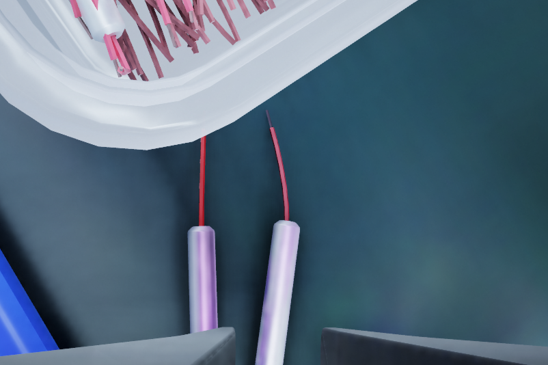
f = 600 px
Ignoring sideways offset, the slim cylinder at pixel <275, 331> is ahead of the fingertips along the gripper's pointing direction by 1.9 cm.
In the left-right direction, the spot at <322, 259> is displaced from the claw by 1.3 cm right.
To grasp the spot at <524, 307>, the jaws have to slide right.
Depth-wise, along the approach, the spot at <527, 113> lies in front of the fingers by 5.5 cm.
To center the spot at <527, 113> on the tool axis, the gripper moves 6.9 cm right and 4.2 cm up.
